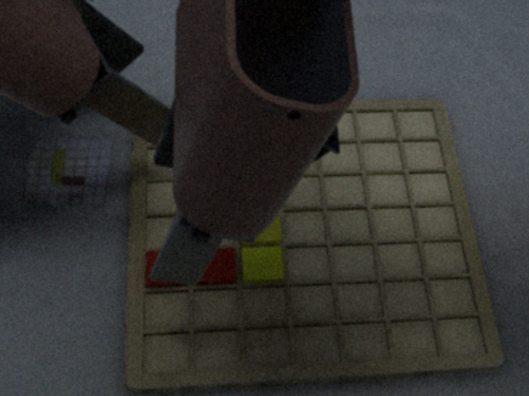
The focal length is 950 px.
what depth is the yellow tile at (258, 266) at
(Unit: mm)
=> Estimated at 596 mm.
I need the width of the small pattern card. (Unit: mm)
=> Roughly 54 mm.
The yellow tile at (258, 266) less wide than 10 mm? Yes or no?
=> no
